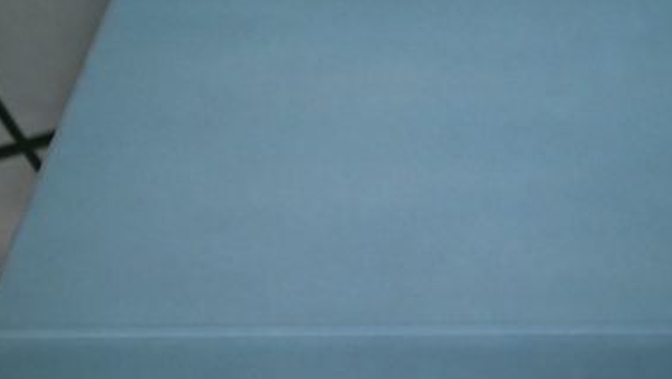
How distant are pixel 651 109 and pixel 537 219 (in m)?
0.021

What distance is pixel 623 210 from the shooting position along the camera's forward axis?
93 mm

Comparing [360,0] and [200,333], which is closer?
[200,333]

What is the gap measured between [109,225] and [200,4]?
3.8cm

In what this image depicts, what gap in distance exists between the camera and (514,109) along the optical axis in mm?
105

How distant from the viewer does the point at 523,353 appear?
0.083 meters

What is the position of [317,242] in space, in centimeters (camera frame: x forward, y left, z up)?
(9.2, 0.2, -0.5)

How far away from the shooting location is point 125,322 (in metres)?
0.086

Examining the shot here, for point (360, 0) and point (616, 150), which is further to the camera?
point (360, 0)

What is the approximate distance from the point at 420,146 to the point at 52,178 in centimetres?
3.5

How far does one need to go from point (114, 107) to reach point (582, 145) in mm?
48

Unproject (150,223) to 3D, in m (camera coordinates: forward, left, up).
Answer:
(0.095, 0.017, -0.003)

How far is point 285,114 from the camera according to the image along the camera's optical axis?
10.6 centimetres

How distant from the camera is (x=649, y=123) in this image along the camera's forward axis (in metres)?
0.102

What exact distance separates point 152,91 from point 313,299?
36mm

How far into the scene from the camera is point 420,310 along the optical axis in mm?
85

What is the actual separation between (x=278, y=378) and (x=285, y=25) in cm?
4.8

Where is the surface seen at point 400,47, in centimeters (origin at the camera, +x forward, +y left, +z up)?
(11.5, -0.7, 1.6)

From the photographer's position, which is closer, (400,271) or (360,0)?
(400,271)

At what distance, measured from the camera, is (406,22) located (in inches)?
4.69

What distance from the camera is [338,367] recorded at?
0.280 feet
